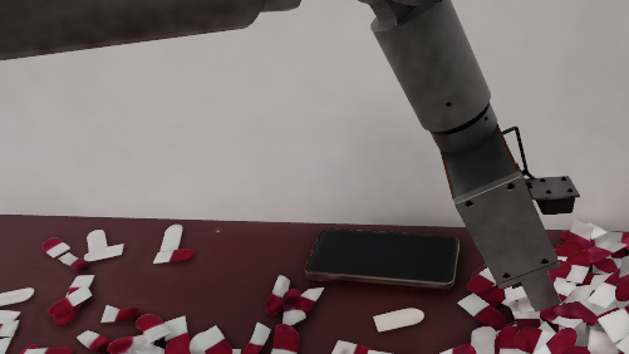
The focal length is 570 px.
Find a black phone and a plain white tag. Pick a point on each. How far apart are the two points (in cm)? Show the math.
Black phone: pixel (379, 264), depth ≈ 63.7 cm
Plain white tag: pixel (403, 315), depth ≈ 58.3 cm
Offset across the image ≈ 5.2 cm
Depth offset = 63.7 − 58.3 = 5.4 cm
Total distance = √(offset across the image² + depth offset²) = √(5.2² + 5.4²) = 7.5 cm
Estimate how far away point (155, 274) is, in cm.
69.6
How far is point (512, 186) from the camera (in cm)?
34.4
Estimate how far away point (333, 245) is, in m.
0.674
